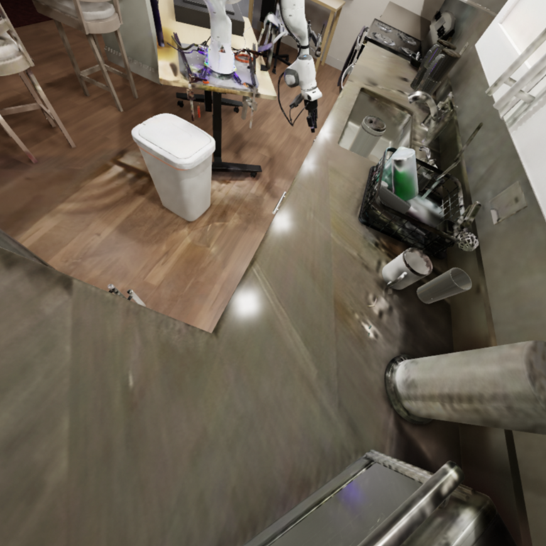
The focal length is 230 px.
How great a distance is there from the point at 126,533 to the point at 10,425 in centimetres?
25.5

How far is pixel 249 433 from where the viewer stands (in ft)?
1.561

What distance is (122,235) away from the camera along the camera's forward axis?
158.7 centimetres

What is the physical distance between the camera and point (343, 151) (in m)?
0.941

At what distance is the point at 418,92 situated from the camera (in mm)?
958

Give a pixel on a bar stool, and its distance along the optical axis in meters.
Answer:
[78, 2], 1.430 meters

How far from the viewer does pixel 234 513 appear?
0.428m

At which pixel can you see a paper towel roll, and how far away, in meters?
[540, 387], 0.289 meters

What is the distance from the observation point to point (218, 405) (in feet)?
1.595

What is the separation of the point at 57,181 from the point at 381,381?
7.464 ft

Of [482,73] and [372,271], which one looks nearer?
[372,271]

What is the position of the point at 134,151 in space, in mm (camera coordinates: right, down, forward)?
(-1133, -1050, 1912)

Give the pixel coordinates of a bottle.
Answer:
(407,176)

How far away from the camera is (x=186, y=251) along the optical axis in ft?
5.322

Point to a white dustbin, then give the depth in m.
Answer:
(189, 196), 1.477 m

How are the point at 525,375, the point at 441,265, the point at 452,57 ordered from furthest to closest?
the point at 452,57
the point at 441,265
the point at 525,375

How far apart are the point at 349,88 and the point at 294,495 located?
1.759 m

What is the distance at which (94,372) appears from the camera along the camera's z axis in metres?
0.475

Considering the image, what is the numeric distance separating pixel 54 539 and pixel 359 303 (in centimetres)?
68.3

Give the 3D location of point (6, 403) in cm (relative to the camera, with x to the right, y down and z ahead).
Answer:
(-44.1, 21.1, 43.9)

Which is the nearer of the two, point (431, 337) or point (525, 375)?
point (525, 375)

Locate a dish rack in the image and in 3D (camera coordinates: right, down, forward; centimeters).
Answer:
(395, 213), at (39.0, -19.6, 66.7)
